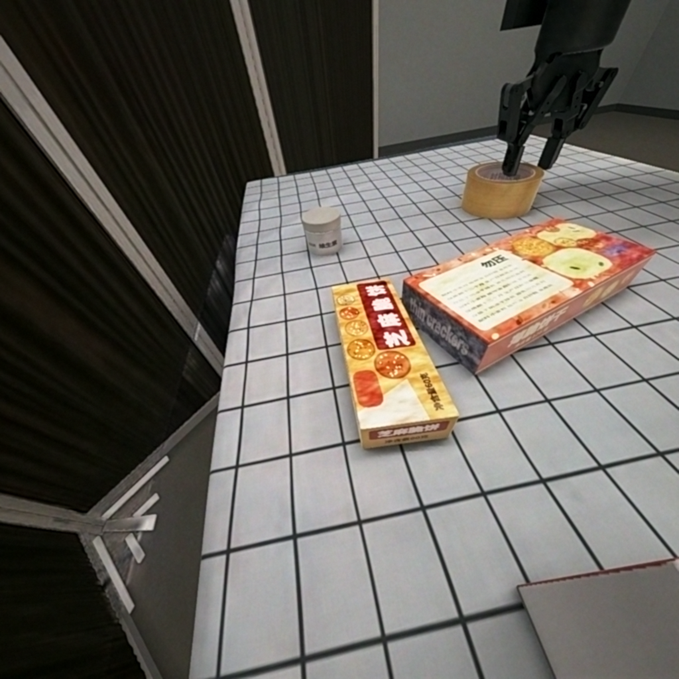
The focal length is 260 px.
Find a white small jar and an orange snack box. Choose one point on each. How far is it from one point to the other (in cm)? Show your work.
White small jar: pixel (315, 244), depth ≈ 35.7 cm
Orange snack box: pixel (533, 279), depth ≈ 22.5 cm
Difference in the image plane ≈ 21.2 cm
Depth difference = 35.7 - 22.5 = 13.2 cm
Distance = sqrt(difference in the image plane^2 + depth difference^2) = sqrt(21.2^2 + 13.2^2) = 25.0 cm
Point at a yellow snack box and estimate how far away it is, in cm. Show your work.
Location: (386, 350)
Opposite edges: (346, 370), (428, 354)
Size in the image = sqrt((428 - 346)^2 + (370 - 354)^2) = 84 px
True size ≈ 6.1 cm
Depth = focal length * true size / size in the image = 260 * 6.1 / 84 = 18.9 cm
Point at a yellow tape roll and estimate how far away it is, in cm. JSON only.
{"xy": [505, 201], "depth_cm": 36.7}
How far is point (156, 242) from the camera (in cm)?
66.4
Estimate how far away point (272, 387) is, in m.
0.230
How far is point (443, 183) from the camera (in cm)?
50.2
